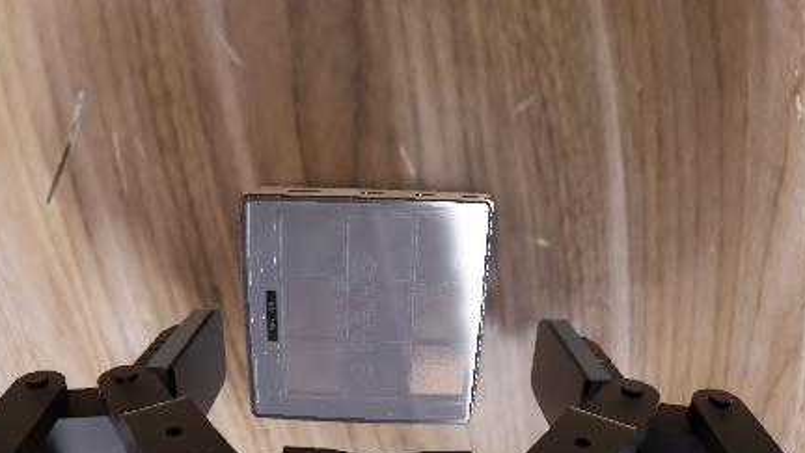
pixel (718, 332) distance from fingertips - 119 mm
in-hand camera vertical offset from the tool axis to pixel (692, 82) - 74 mm up
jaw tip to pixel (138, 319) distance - 79 mm
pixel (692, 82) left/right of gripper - right
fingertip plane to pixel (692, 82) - 14 mm
